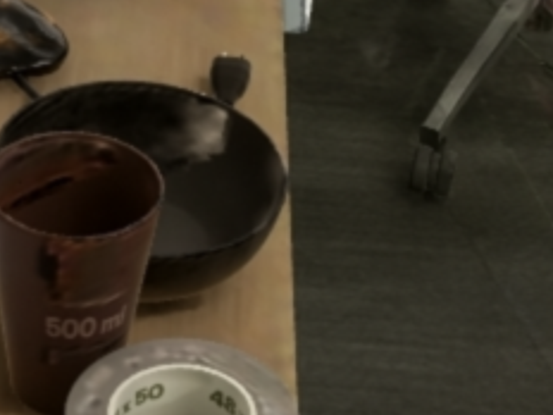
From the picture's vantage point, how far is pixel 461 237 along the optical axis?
92.43 inches

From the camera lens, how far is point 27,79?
48.54 inches

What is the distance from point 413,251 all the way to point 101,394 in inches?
55.55

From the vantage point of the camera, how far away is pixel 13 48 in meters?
1.223

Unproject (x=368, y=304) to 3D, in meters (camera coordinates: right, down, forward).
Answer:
(0.109, 0.115, 2.223)

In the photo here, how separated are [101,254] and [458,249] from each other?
4.807 ft

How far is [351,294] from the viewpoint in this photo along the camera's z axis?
2234mm

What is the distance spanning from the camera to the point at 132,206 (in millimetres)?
960

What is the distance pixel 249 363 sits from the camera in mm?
956

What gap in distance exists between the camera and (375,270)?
2.275m

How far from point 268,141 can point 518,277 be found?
123.5 cm

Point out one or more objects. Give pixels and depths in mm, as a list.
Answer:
- brown cup (53, 251): 891 mm

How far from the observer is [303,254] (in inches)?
90.04

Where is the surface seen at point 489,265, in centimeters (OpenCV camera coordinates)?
(26.3, 7.2, 230.7)
